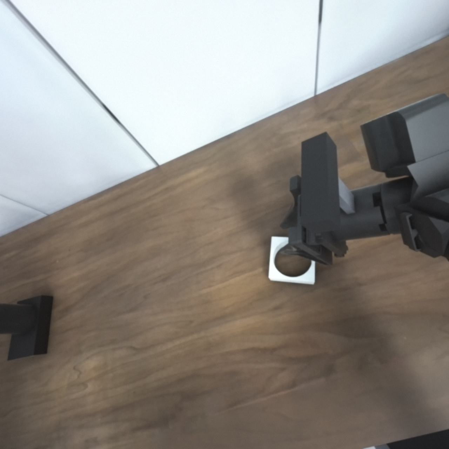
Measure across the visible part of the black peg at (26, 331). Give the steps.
True span ≈ 11.8 cm
Edges: (26, 298), (26, 357)
Span in the image = 357 − 298 = 59 px
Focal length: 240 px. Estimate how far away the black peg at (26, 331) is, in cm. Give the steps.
Depth = focal length × true span ÷ span in the image = 240 × 11.8 ÷ 59 = 48.0 cm
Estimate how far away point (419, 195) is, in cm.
20.3
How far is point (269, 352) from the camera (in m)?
0.39
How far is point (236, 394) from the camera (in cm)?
38.2
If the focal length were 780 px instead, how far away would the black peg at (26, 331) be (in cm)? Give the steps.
Depth = focal length × true span ÷ span in the image = 780 × 11.8 ÷ 59 = 156.0 cm
